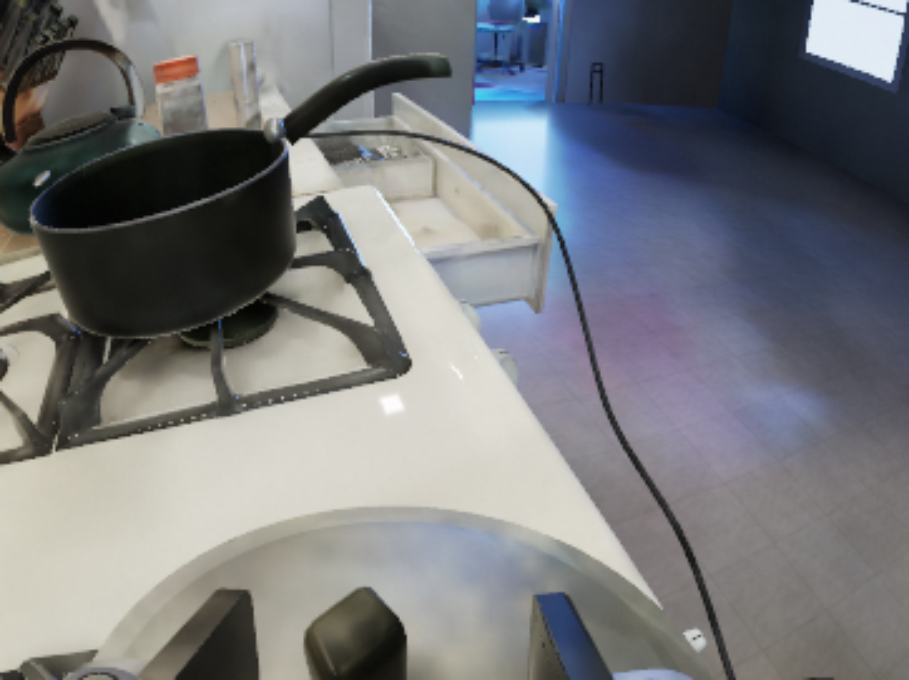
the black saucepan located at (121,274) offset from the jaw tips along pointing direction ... 8 inches
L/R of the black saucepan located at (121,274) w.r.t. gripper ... left
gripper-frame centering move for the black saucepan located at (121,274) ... left 7 inches, up 4 inches
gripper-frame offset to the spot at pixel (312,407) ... left 2 inches, up 1 inch, forward 9 inches
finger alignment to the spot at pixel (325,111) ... left 3 inches, up 9 inches
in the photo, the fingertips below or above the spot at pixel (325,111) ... below
